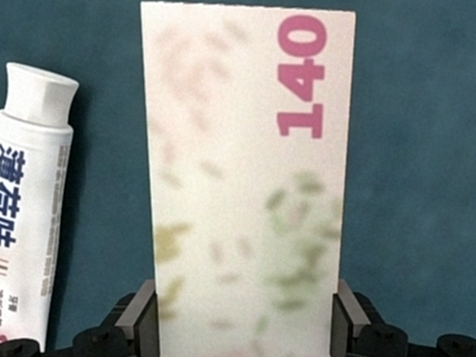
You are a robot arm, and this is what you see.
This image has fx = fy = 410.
Lateral shift needed to align the end effector with the white toothpaste tube @ x=2, y=209, in centimeters? Positive means left. 12.1
Gripper-frame vertical error to the white toothpaste tube @ x=2, y=209, in centimeters? Count down as positive. -2.3
what depth is the white toothpaste tube @ x=2, y=209 at
[centimeters] 20.5
